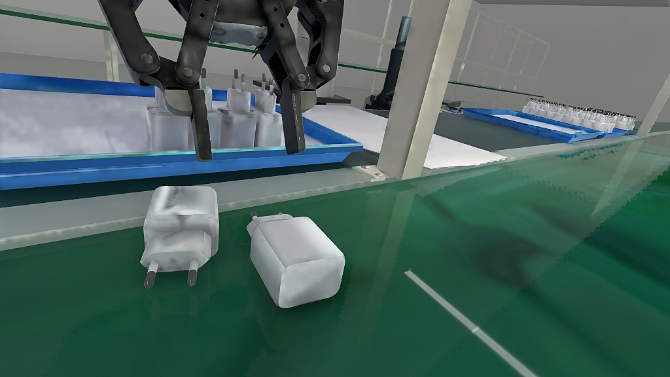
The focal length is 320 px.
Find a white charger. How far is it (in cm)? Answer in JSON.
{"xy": [306, 269], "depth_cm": 16.2}
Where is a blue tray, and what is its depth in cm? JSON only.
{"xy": [326, 151], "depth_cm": 35.2}
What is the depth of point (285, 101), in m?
0.20
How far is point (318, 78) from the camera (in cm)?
20.5
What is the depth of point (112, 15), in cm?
14.9
